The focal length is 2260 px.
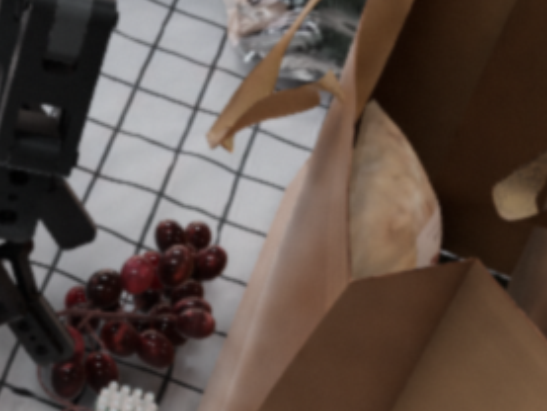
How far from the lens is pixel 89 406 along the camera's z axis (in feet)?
3.72

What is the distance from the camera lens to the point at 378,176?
45.90 inches

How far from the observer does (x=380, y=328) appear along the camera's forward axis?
0.87m

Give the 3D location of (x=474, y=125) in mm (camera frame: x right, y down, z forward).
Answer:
(109, -44, 1235)

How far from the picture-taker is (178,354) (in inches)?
46.64

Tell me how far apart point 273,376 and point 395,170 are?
30.7 centimetres

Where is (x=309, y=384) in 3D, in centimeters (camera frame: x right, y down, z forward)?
(1.4, 6.9, 88.4)

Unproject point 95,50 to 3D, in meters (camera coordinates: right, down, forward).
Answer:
(-0.050, -0.044, 0.641)

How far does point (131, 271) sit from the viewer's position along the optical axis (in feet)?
3.76

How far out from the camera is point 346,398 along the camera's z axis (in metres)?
0.90

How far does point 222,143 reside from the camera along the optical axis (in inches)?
41.78

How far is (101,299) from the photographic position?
1.14 m

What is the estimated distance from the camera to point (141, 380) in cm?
116.1
